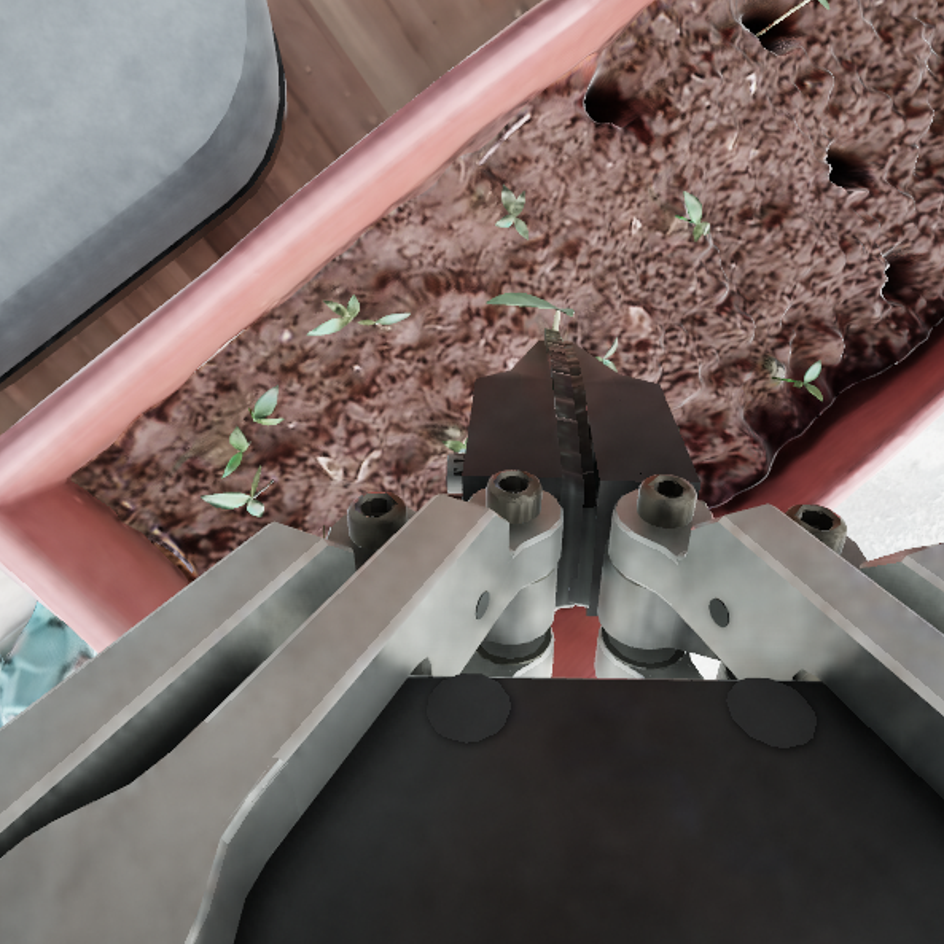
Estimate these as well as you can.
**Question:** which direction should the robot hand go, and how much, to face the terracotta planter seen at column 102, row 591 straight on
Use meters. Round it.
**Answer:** 0.13 to the left / 0.09 down

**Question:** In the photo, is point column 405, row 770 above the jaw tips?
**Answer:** no

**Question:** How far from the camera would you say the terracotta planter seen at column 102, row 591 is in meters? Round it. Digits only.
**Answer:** 0.20

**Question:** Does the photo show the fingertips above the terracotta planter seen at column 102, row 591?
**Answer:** yes

